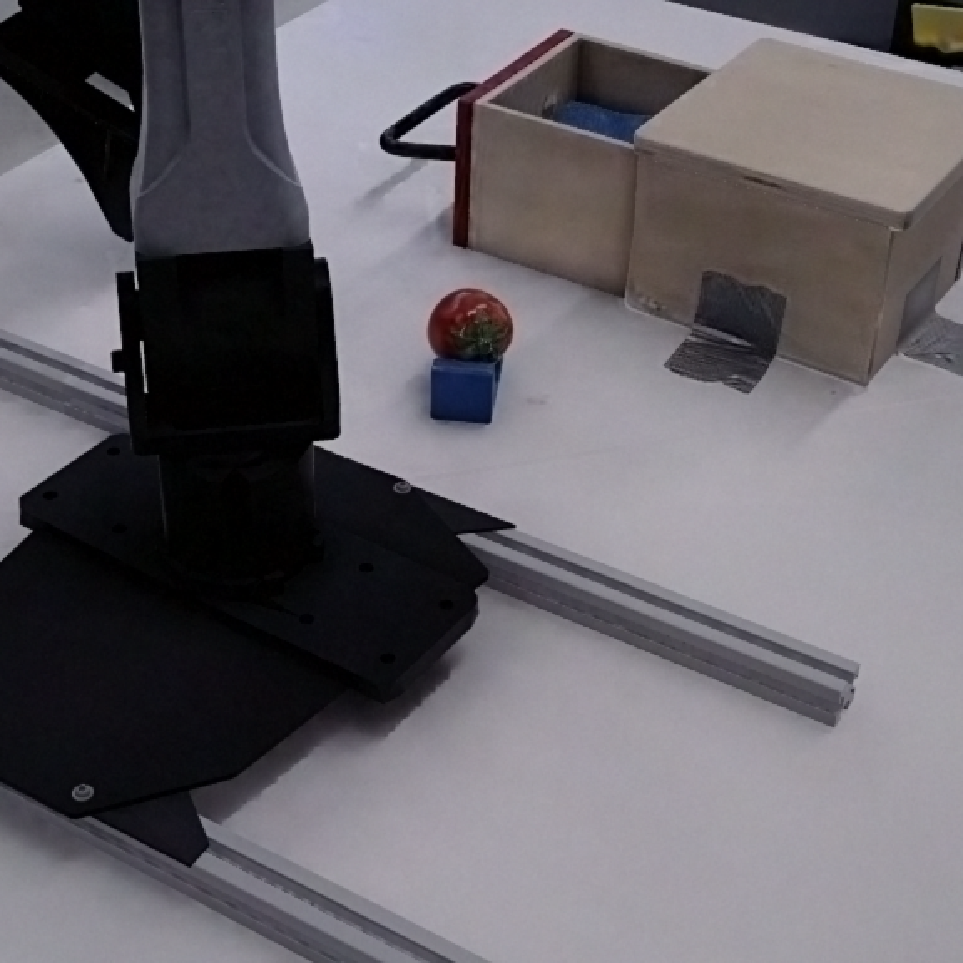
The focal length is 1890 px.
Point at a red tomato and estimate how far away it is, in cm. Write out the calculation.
Pixel: (472, 330)
Edge pixels: (428, 322), (512, 327)
Size in the image = √((512 - 428)² + (327 - 322)²) = 84 px
Physical size ≈ 4.1 cm
Distance from the camera = focal length · physical size / size in the image = 1890 · 4.1 / 84 = 92.2 cm
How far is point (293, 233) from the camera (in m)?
0.703
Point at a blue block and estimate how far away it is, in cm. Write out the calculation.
Pixel: (452, 400)
Edge pixels: (431, 388), (497, 390)
Size in the image = √((497 - 431)² + (390 - 388)²) = 66 px
Physical size ≈ 3.3 cm
Distance from the camera = focal length · physical size / size in the image = 1890 · 3.3 / 66 = 94.5 cm
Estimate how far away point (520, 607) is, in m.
0.809
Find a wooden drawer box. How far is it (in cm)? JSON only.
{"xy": [881, 196], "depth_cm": 89.3}
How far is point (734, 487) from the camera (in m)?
0.881
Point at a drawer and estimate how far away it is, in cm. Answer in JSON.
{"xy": [555, 209], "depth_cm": 101.2}
